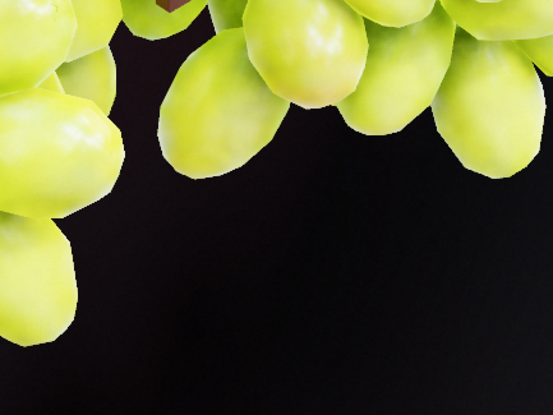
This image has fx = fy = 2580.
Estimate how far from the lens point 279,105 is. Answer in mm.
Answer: The camera is 458 millimeters from point 279,105.
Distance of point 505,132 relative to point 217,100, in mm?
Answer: Somewhere around 53 millimeters.
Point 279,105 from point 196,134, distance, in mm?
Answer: My estimate is 16 millimeters.
